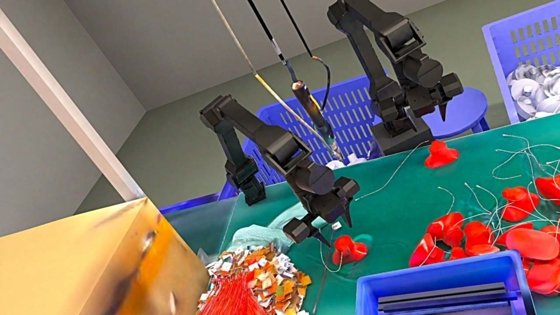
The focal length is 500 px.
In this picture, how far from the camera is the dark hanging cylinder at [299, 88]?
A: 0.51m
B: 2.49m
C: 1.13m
C: 1.13m

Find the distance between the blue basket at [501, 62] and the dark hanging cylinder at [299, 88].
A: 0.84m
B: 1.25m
B: 1.25m

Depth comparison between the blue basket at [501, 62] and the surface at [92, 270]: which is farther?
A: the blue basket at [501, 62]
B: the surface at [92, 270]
A: the blue basket at [501, 62]

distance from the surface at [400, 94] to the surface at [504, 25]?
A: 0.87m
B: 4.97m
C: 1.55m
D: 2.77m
A: 0.87m

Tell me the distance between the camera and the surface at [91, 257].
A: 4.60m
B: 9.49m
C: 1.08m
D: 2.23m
C: 1.08m

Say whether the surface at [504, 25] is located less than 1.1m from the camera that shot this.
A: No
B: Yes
A: No

